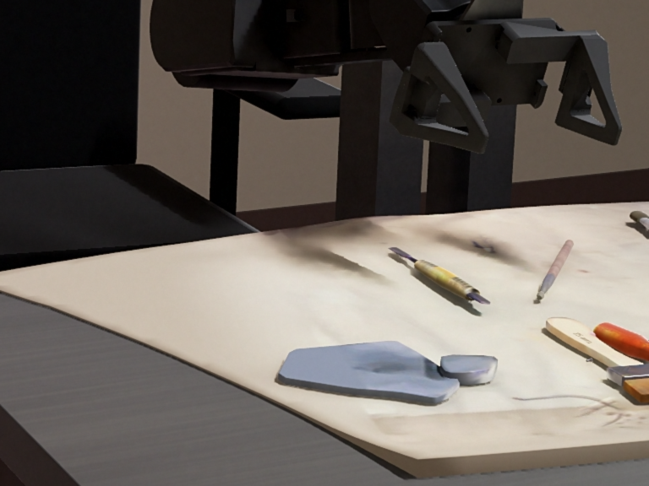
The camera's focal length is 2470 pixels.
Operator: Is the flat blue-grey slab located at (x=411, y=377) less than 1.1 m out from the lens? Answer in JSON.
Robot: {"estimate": false}
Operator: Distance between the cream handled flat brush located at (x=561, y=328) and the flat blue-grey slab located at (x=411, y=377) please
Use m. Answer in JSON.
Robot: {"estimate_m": 0.14}
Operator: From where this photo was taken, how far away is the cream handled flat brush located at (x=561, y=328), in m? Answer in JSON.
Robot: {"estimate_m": 1.49}
